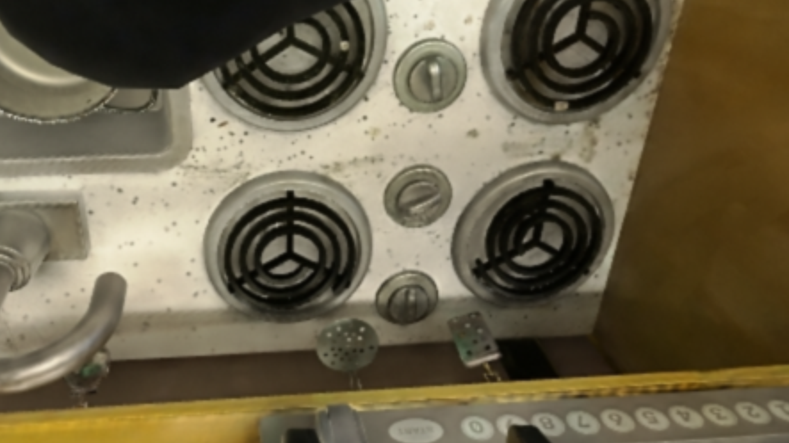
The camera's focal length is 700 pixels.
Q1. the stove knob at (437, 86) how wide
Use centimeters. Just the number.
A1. 3.4

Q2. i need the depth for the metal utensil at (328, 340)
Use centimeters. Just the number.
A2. 53.0

